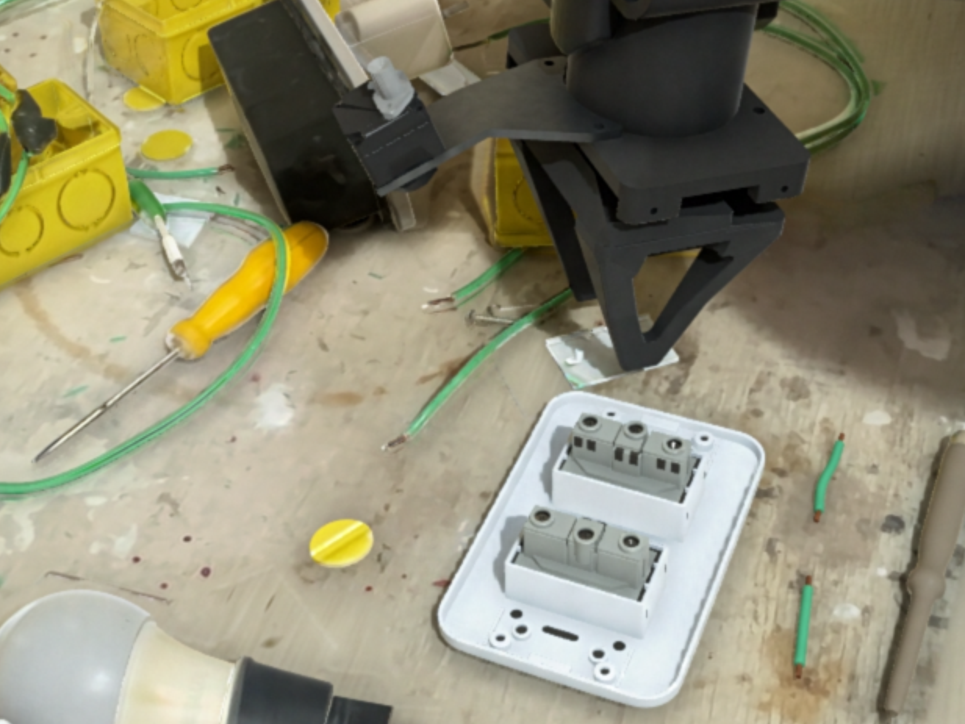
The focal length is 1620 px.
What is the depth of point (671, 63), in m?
0.49
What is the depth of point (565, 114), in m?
0.51
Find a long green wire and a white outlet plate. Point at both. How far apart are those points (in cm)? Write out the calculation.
Long green wire: at (269, 316), depth ~ 60.8 cm
White outlet plate: at (624, 488), depth ~ 52.5 cm
Difference in the image plane ~ 13.6 cm
Depth difference = 60.8 - 52.5 = 8.3 cm
Distance = sqrt(difference in the image plane**2 + depth difference**2) = sqrt(13.6**2 + 8.3**2) = 15.9 cm
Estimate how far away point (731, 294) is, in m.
0.63
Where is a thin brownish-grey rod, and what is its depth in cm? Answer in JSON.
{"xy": [931, 580], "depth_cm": 50.3}
